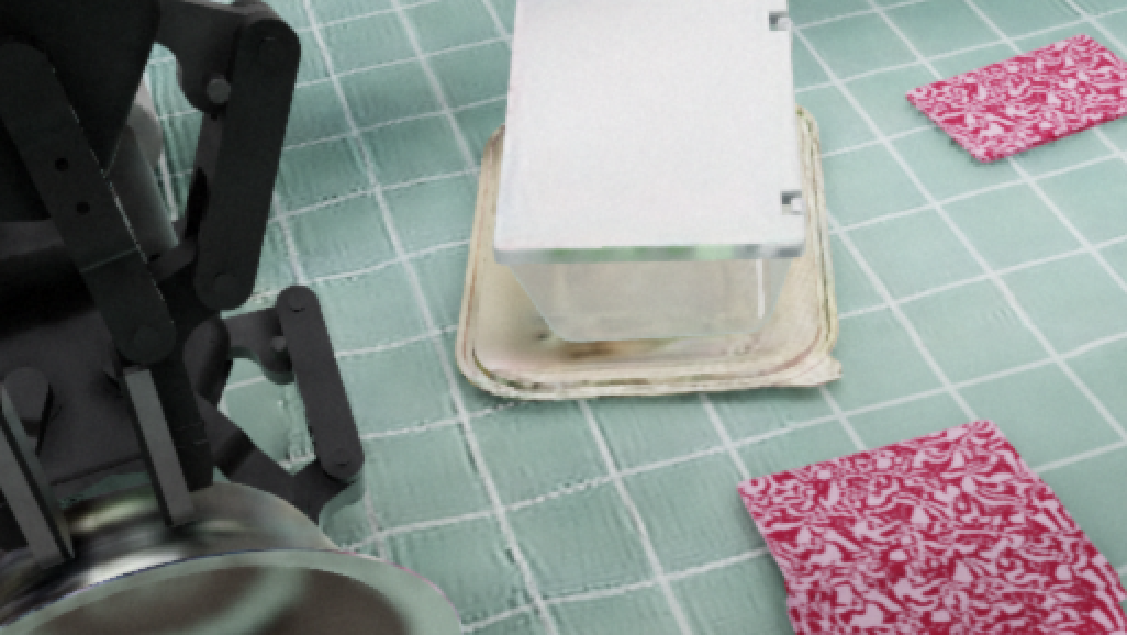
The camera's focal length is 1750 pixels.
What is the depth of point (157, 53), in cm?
77.0
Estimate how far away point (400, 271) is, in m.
0.641
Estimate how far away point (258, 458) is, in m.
0.477
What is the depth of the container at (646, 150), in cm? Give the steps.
Physical size ≈ 9.8 cm
Edges: (500, 169), (799, 159)
Size in the image = √((799 − 500)² + (169 − 159)²) = 299 px
Distance from the camera = focal length × physical size ÷ size in the image = 1750 × 9.8 ÷ 299 = 57.4 cm
